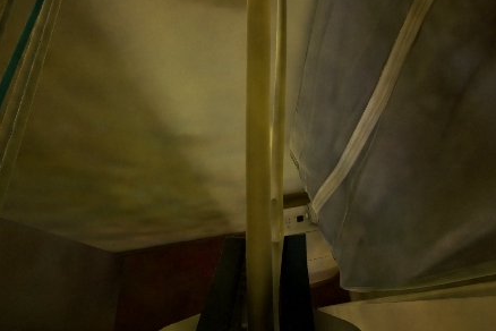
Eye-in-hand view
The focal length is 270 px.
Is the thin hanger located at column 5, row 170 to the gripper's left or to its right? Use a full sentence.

To reach the thin hanger located at column 5, row 170, the hand has to go left.

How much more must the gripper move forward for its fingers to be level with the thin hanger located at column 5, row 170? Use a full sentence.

Moving straight along its axis, the tool tip reaches the level of the thin hanger located at column 5, row 170 after 11 cm.

